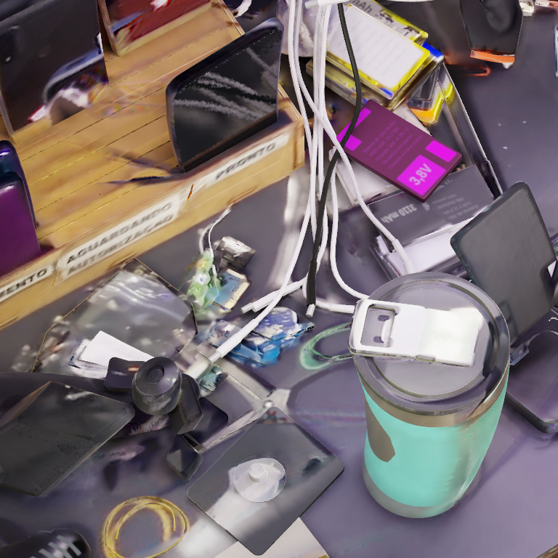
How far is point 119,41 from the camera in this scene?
144.5 cm

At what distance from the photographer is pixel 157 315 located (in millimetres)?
1435

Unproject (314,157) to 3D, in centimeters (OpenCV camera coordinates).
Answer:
(2.4, -8.3, 147.7)

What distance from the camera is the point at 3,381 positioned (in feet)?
4.553

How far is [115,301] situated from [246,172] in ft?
0.408

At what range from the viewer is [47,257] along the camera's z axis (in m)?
1.397

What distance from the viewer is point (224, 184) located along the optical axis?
1451 mm

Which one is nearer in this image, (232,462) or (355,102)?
(232,462)

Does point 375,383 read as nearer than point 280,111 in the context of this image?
Yes

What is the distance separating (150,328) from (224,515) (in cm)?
14.2

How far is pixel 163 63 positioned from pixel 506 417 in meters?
0.331

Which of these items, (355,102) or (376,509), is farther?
(355,102)

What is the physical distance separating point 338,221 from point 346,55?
0.391 feet

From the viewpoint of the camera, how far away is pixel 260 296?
4.748ft

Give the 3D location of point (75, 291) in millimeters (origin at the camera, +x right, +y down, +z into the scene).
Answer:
(-137, 9, 1453)

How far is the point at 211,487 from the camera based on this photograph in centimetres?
137.7

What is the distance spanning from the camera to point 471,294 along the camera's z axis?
1.248 metres
